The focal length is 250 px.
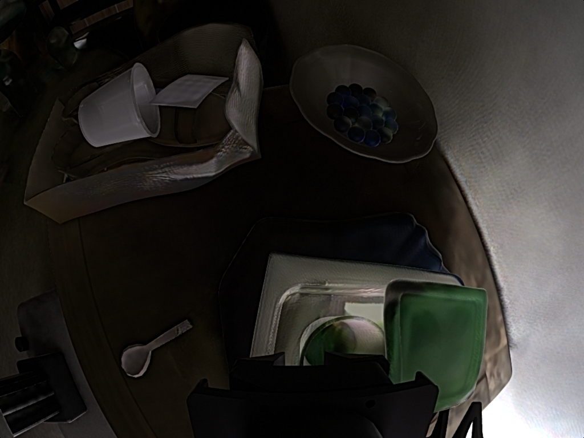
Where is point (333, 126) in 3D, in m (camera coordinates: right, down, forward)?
(0.054, -0.119, 0.306)

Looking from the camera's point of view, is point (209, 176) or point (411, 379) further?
point (209, 176)

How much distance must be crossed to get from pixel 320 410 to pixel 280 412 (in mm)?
15

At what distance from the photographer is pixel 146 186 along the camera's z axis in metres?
0.24

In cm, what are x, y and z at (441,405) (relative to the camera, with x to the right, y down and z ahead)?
(14.2, 17.8, 16.3)

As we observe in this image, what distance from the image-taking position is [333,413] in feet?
0.23

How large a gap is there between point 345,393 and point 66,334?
65.0 cm

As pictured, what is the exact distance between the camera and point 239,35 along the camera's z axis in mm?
270

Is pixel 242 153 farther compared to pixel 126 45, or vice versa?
pixel 126 45

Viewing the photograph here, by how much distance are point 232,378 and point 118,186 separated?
0.762ft

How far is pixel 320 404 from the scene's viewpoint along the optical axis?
7.4 centimetres

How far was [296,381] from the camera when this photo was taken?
9.2 cm

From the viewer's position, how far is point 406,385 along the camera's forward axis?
0.08 meters

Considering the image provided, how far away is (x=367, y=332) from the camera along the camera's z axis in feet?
0.71

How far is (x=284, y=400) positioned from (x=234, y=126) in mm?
230

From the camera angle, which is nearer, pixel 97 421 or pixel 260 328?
pixel 260 328

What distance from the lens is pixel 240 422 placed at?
2.89 inches
